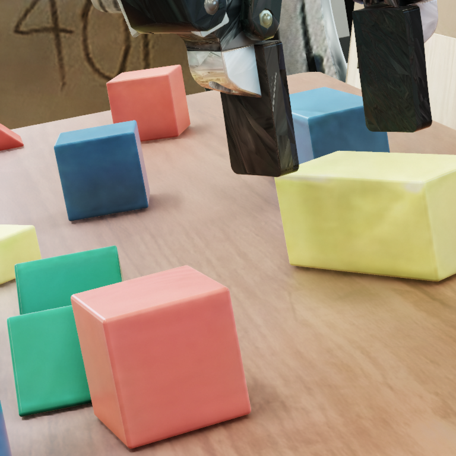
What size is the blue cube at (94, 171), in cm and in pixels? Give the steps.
Physical size: about 3.3 cm
Edges: (60, 178), (144, 163)
Size in pixels = sqrt((144 - 60)^2 + (178 - 163)^2) = 85 px
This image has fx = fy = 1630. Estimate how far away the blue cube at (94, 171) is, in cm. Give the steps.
Depth = focal length * physical size / size in pixels = 1630 * 3.3 / 85 = 63.3 cm
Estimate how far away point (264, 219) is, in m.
0.556
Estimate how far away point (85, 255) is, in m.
0.461
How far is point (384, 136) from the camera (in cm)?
57.6
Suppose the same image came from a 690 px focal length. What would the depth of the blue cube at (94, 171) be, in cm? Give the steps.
Depth = focal length * physical size / size in pixels = 690 * 3.3 / 85 = 26.8 cm
